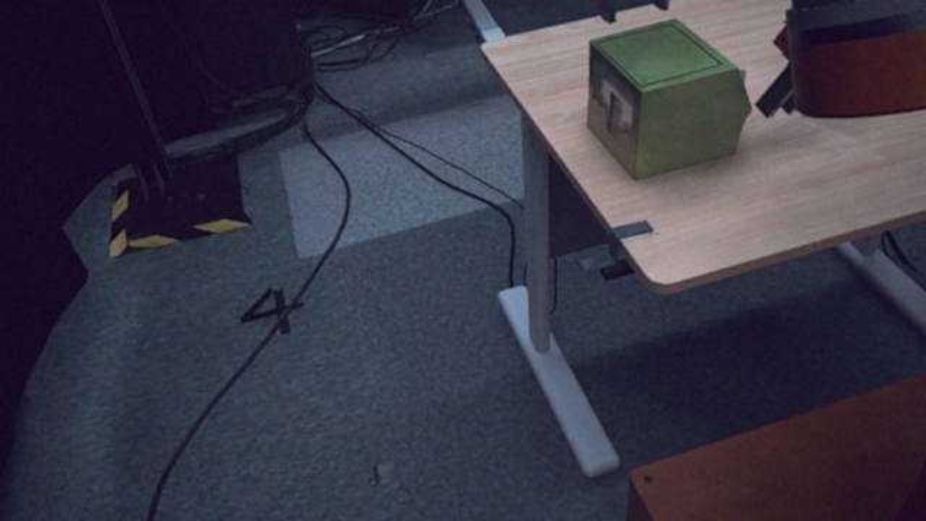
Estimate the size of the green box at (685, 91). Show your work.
Physical size ≈ 20.5 cm
Edges: (587, 117), (744, 76)
Size in pixels = sqrt((744 - 587)^2 + (117 - 76)^2) = 162 px
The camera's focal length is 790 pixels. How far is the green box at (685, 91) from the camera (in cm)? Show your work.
Depth = focal length * physical size / size in pixels = 790 * 20.5 / 162 = 100.0 cm
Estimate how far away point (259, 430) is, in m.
1.50
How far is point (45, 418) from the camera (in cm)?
155.8
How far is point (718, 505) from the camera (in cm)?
102.5
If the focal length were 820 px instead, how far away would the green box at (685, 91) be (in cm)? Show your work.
Depth = focal length * physical size / size in pixels = 820 * 20.5 / 162 = 103.8 cm
